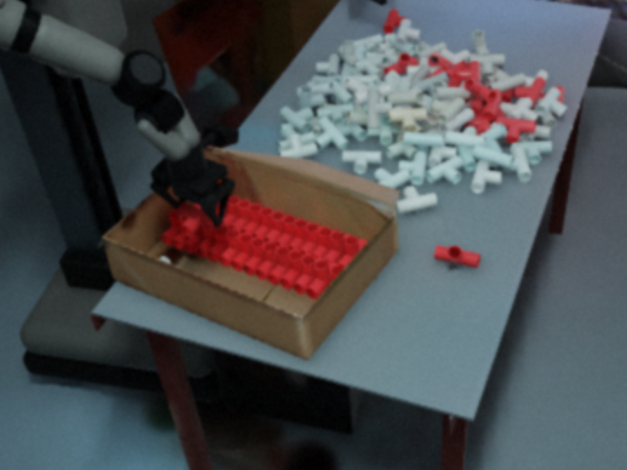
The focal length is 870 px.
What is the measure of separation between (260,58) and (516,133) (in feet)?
4.109

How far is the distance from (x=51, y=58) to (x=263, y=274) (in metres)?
0.500

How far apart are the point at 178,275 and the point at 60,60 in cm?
37.8

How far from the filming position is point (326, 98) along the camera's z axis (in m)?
1.814

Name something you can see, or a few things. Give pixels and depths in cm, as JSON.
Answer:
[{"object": "white tee", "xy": [411, 194], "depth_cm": 155.0}, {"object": "open cardboard packing box", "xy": [199, 293], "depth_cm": 135.8}]

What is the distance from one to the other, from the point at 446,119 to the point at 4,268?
55.18 inches

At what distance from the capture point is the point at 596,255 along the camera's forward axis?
90.30 inches

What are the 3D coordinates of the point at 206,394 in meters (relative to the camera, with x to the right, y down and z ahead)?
(-0.240, 0.357, 1.956)

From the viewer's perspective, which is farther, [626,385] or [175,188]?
[626,385]

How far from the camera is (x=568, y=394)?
1.977m

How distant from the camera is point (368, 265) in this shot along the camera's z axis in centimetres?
139.0

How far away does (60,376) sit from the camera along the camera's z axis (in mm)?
2052

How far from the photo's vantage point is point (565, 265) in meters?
2.275

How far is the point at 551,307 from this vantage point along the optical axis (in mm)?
2173

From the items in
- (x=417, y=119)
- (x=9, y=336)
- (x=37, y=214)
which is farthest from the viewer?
(x=37, y=214)

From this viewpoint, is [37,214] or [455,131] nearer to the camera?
[455,131]

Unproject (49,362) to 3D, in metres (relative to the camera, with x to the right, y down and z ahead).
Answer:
(-0.614, 0.298, 2.035)

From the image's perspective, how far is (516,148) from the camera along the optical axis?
1623 millimetres
